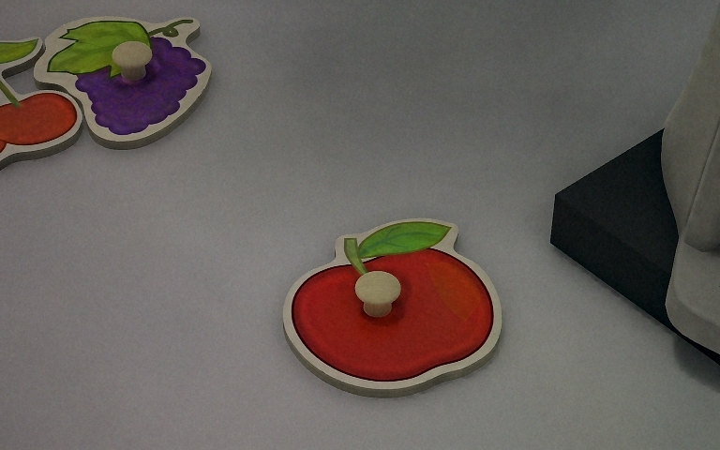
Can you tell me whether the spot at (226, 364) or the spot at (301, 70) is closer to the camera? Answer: spot at (226, 364)
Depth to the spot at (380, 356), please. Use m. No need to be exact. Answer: 0.52
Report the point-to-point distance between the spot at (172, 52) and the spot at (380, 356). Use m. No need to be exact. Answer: 0.16
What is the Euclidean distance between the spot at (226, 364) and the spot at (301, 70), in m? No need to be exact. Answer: 0.14
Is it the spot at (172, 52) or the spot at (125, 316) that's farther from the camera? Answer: spot at (172, 52)
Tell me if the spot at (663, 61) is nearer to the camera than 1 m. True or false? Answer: True.
